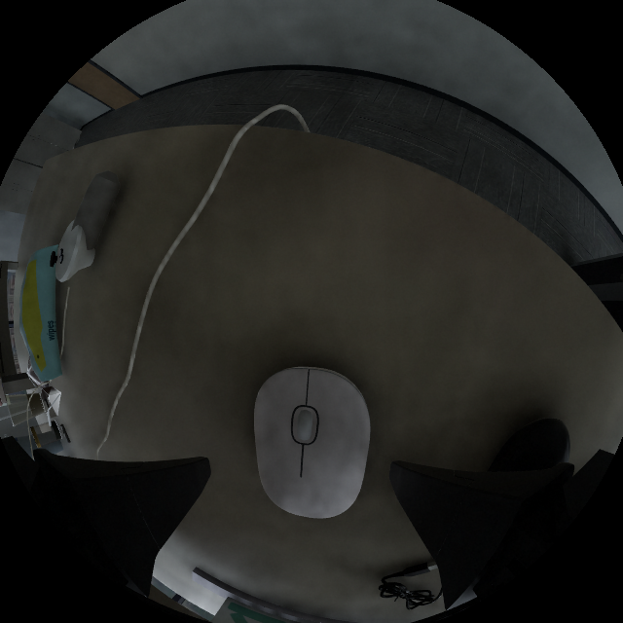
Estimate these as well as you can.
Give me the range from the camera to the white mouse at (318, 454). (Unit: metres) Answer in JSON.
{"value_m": 0.09}
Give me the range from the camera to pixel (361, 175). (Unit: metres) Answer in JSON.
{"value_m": 0.10}
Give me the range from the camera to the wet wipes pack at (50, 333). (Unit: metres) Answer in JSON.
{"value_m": 0.18}
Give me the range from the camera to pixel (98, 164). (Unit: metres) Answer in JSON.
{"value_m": 0.18}
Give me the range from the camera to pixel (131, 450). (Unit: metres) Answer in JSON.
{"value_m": 0.16}
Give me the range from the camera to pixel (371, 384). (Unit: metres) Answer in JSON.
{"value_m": 0.11}
